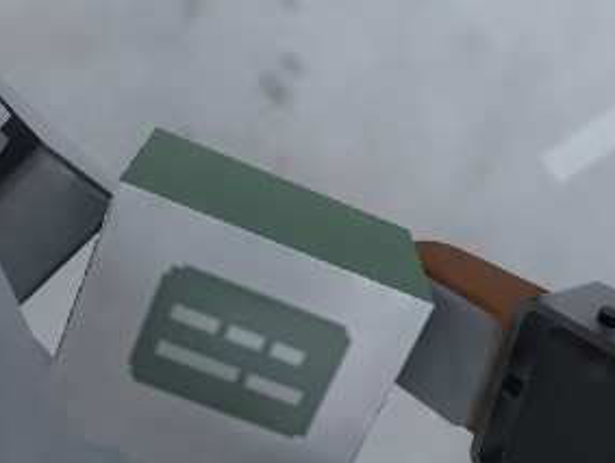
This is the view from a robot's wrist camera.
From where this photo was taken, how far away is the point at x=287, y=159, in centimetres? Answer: ~25.4cm
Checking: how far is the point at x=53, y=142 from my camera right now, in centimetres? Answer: ~15.7cm
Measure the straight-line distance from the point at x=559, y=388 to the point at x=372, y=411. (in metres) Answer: ~0.032m
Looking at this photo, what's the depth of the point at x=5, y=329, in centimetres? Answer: ~6.9cm
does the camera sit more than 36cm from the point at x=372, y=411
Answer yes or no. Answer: no
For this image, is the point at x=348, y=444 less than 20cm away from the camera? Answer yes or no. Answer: yes
